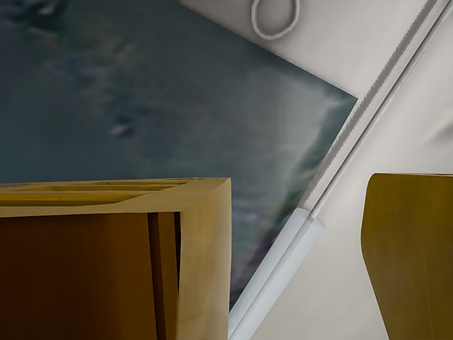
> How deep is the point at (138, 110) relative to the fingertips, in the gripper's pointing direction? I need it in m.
0.050
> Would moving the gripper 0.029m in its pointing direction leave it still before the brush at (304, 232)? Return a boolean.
True
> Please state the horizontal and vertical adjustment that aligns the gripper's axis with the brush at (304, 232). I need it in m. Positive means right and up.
(0.009, -0.027)
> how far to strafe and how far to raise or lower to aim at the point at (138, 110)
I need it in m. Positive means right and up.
(-0.036, 0.006)
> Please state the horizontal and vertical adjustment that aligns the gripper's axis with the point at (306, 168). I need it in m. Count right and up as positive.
(0.010, -0.012)
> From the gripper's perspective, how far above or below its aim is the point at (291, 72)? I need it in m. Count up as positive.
0.015
